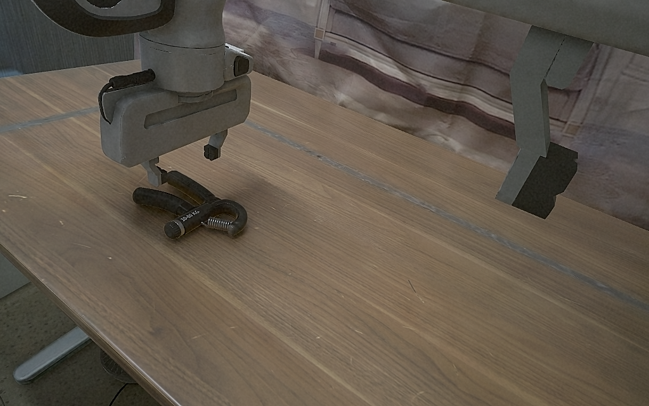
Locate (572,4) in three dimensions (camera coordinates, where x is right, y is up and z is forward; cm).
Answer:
(5.2, 4.1, 8.1)

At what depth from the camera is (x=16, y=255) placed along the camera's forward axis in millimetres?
424

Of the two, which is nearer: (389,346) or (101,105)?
(101,105)

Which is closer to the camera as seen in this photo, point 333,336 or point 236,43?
point 333,336

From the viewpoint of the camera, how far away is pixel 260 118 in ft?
2.721

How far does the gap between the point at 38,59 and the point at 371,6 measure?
67.94 inches

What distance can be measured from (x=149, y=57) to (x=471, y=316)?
1.513ft

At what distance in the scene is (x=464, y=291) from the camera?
50.4cm

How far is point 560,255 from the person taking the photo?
0.610 metres

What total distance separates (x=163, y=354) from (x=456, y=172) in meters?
0.625

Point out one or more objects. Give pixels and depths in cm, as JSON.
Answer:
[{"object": "black grip strengthener", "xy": [196, 216], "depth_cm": 49.9}]

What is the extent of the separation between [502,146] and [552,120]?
11.3cm

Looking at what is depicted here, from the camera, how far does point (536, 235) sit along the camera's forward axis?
644 mm

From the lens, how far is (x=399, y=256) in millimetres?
538

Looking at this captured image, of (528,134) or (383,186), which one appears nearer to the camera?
(528,134)

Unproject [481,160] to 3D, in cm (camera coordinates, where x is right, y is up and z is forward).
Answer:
(34.4, 9.3, 84.7)

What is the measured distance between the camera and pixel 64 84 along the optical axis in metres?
0.797

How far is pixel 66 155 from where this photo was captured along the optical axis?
0.595 metres
